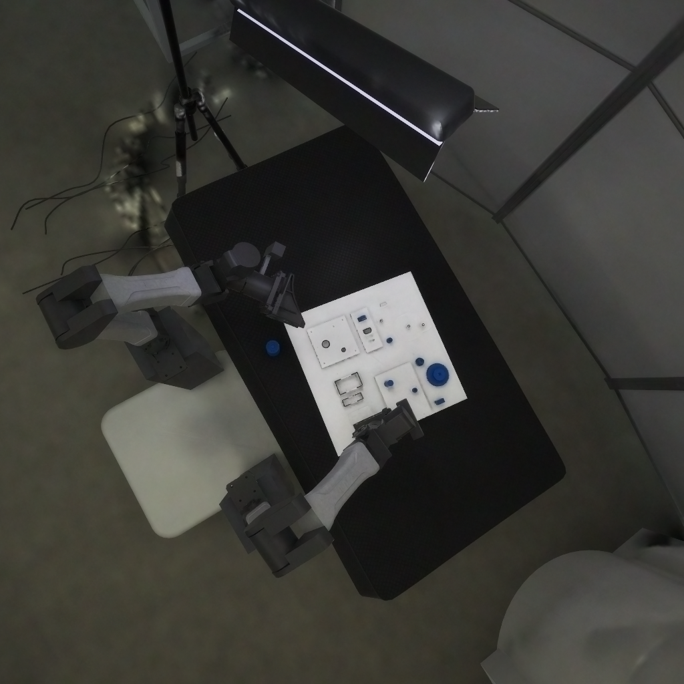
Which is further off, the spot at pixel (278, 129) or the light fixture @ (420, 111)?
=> The spot at pixel (278, 129)
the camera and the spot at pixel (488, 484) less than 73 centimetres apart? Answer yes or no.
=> No
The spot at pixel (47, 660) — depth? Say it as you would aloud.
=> One hundred sixty centimetres
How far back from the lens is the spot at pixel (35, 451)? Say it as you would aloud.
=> One hundred seventy centimetres
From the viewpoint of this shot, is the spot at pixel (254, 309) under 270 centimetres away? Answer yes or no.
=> Yes
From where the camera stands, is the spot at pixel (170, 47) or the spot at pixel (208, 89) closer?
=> The spot at pixel (170, 47)
